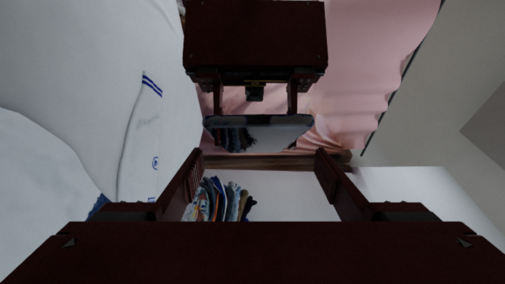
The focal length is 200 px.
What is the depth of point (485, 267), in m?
0.064
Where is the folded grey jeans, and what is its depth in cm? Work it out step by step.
Position in the image: (229, 190)
Edge pixels: (229, 186), (229, 220)
Span in the image = 220 - 186 = 34 px
Real span ≈ 21.6 cm
Distance from the camera = focal length * real span / span in the image = 200 * 21.6 / 34 = 127.1 cm
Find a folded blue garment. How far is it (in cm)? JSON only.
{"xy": [220, 188], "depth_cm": 126.0}
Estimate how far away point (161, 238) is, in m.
0.074
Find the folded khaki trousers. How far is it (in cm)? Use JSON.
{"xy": [245, 194], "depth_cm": 134.2}
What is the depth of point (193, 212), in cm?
110.4
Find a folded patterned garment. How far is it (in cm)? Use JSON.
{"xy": [202, 213], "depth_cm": 111.5}
